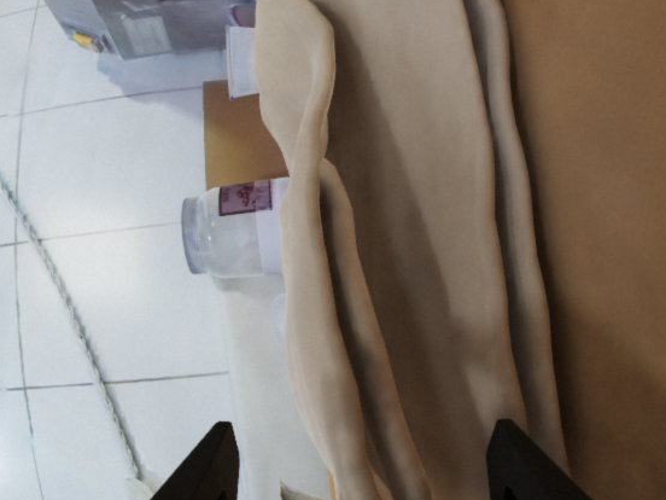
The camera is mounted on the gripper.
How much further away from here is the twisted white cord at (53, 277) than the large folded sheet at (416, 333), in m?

0.573 metres

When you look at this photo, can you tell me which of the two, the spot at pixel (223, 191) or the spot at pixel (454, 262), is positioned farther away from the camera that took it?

the spot at pixel (223, 191)

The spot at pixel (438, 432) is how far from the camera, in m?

0.150 metres

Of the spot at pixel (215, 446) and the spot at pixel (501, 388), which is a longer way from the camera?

the spot at pixel (501, 388)

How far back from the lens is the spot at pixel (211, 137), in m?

0.807 metres

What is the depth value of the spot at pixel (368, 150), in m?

0.215 metres

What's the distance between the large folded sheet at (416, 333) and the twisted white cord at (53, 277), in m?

0.759 metres

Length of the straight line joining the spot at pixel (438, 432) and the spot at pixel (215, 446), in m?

0.087 metres

